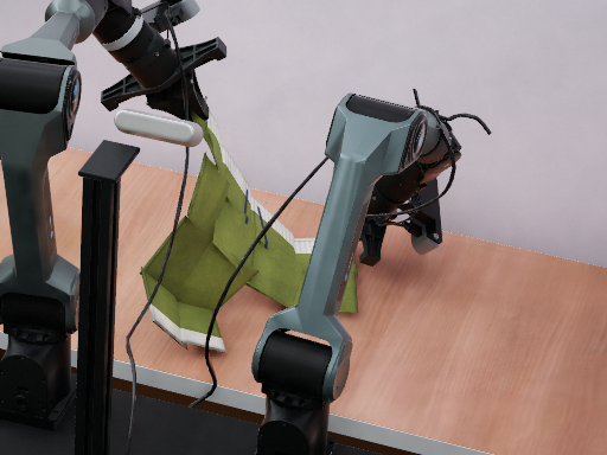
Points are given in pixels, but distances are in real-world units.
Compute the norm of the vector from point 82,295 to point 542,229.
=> 0.89 metres
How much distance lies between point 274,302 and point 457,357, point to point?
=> 0.24 metres
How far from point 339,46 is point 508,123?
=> 0.24 metres
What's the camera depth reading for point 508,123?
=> 2.94 metres
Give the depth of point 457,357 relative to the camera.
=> 2.79 metres
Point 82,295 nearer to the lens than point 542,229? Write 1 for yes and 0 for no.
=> 1
